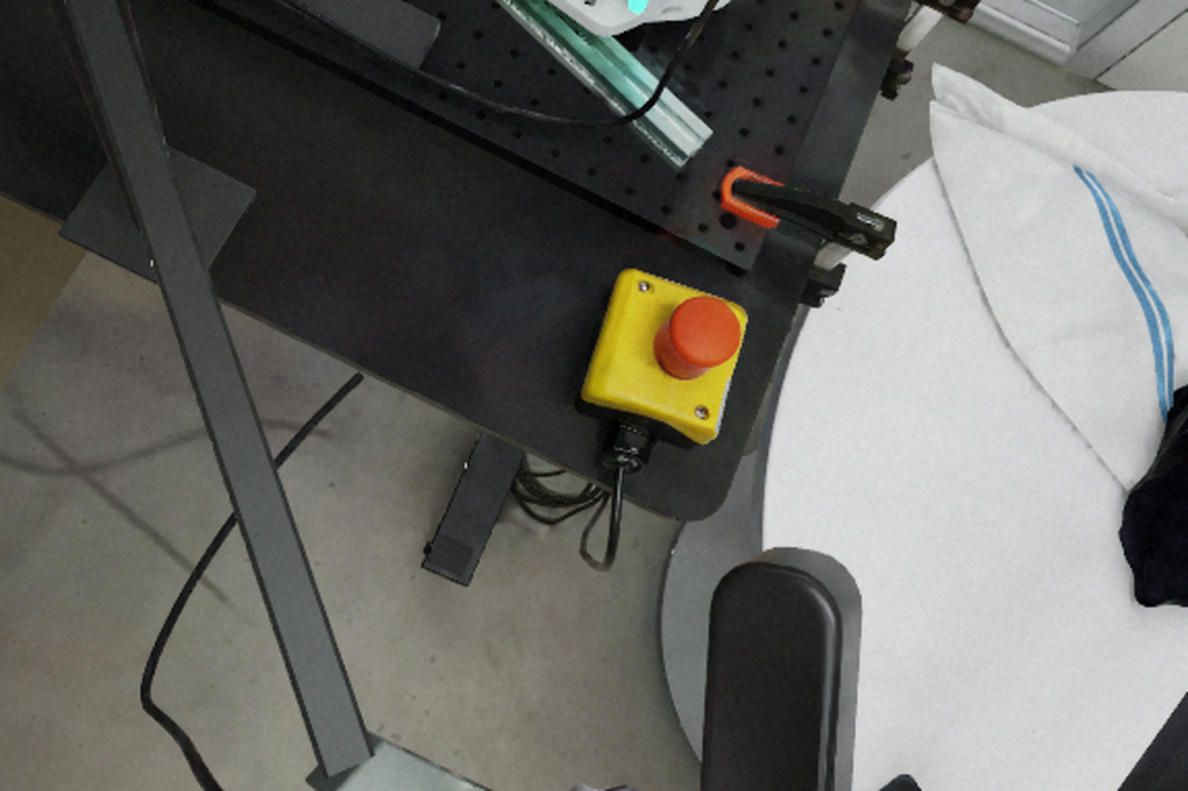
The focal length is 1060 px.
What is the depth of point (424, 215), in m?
0.628
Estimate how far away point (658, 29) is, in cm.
68.6
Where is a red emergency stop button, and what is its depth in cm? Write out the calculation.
Position in the image: (689, 327)
Endpoints: (655, 359), (735, 314)
Apparent size = √((735 − 655)² + (359 − 314)²) = 92 px
Actual size ≈ 4.9 cm
Depth = focal length × actual size ÷ apparent size = 1060 × 4.9 ÷ 92 = 56.5 cm
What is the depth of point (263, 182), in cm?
61.4
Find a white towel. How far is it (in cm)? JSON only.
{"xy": [1058, 263], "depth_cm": 85.6}
